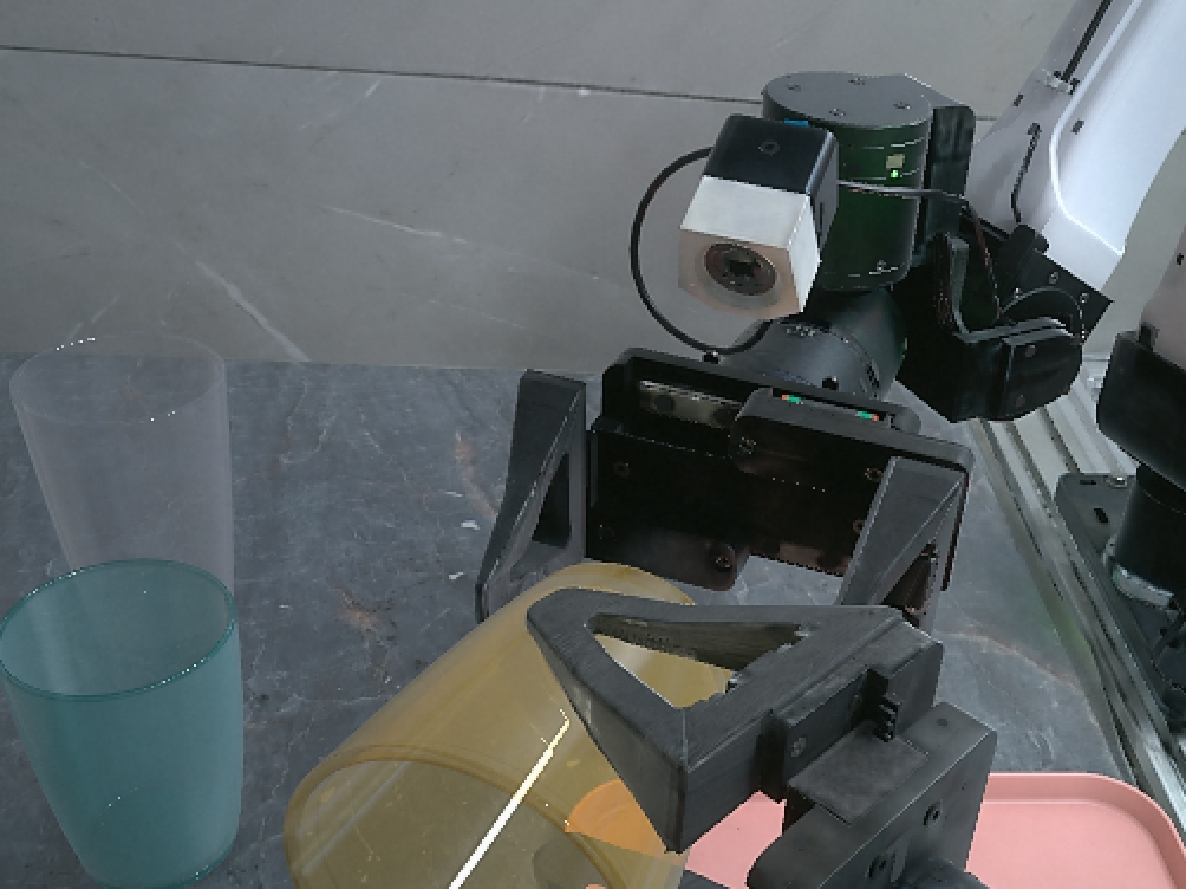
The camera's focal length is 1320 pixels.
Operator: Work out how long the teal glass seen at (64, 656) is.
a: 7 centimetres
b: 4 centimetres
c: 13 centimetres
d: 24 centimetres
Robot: c: 13 centimetres
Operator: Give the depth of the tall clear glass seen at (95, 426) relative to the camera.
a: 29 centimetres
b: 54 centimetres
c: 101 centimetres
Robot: b: 54 centimetres
